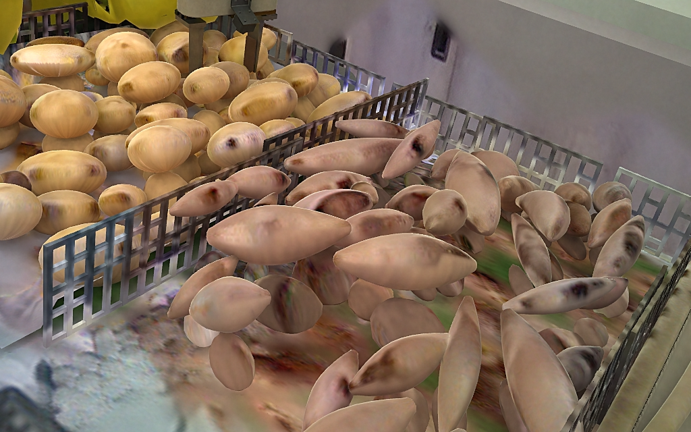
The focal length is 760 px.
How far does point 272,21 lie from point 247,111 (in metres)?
1.460

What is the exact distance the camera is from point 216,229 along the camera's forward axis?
0.687 metres

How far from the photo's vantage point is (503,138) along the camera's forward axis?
2.052 m

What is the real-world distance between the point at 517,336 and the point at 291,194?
0.273 metres

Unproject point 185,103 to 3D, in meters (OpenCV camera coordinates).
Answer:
(-0.230, -0.162, 1.086)

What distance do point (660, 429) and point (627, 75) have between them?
1.368m

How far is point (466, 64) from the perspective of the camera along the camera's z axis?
2014 millimetres

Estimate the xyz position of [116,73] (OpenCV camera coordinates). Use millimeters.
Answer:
(-314, -195, 1034)

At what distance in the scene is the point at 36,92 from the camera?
3.125 feet

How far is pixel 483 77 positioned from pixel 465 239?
1194 mm

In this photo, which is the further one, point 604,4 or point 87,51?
point 604,4

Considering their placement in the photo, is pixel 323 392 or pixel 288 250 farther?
pixel 288 250

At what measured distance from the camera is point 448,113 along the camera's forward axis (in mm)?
2122

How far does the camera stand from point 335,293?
77.6cm

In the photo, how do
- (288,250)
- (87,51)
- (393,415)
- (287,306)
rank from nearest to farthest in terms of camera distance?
(393,415) → (288,250) → (287,306) → (87,51)

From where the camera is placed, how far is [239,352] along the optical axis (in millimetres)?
663

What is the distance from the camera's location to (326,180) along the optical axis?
80.3cm
